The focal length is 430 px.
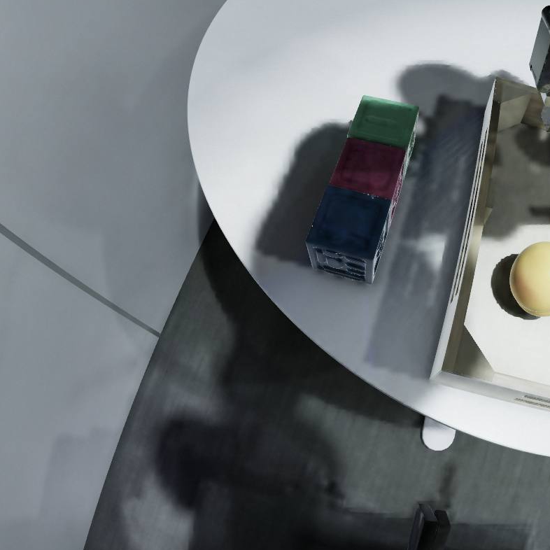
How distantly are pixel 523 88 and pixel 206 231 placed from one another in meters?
1.032

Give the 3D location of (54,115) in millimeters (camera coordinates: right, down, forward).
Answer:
(-382, -264, 640)

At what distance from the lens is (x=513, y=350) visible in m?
0.307

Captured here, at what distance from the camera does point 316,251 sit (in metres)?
0.335

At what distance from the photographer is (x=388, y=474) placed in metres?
0.936

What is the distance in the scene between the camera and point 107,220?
85.8cm

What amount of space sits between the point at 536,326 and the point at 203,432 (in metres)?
0.926

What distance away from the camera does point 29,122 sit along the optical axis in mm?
597

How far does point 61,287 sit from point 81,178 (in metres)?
0.212

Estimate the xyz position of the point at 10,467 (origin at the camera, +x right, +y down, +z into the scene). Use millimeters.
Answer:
(-551, 382, 715)

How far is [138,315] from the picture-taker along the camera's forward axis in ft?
3.478

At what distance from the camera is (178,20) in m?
0.828

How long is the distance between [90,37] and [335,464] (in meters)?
1.044

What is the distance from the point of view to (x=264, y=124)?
17.61 inches

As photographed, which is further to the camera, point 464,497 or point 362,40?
point 464,497

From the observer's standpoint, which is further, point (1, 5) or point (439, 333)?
point (1, 5)

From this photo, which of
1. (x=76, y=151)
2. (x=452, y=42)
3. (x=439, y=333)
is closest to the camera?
(x=439, y=333)
